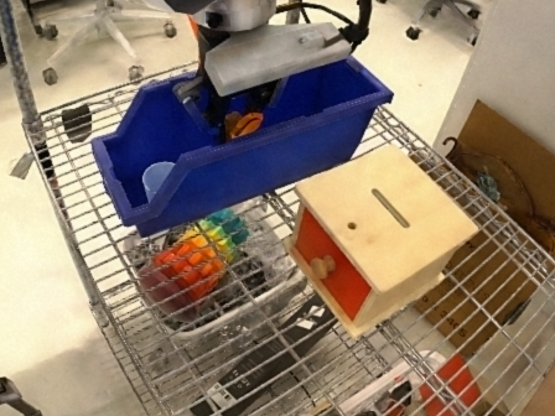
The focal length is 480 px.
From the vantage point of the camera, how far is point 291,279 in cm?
107.4

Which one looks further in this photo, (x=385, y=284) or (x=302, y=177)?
(x=302, y=177)

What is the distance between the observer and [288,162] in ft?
1.949

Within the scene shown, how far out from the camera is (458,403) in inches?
19.06

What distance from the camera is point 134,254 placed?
104.3 centimetres

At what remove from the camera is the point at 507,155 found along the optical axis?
1.251 metres

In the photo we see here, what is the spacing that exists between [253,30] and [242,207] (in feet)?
2.309

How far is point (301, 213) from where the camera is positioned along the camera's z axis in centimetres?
52.9

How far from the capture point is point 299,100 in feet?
2.274

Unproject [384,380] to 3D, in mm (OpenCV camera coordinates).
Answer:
(214, 350, 912)

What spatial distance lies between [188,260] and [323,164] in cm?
42.6

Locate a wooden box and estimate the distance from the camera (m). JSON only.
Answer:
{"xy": [390, 255], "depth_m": 0.461}

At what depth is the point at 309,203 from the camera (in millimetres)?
491

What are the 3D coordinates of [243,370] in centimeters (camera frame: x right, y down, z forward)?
(-7.0, 34.5, 97.7)

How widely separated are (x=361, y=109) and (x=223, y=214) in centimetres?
54.0

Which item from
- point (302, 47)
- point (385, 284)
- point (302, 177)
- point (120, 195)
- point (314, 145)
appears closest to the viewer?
point (302, 47)

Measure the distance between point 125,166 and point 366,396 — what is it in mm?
631

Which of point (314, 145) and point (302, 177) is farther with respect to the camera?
point (302, 177)
